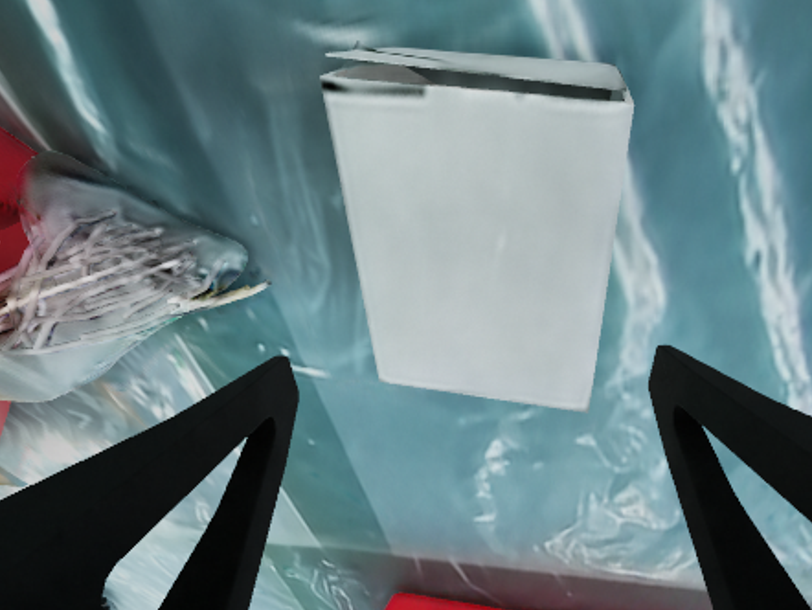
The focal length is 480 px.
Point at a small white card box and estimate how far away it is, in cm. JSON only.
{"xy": [517, 228], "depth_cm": 14.2}
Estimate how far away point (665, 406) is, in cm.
11.1
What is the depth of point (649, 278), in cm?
20.7
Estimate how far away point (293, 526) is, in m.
0.384
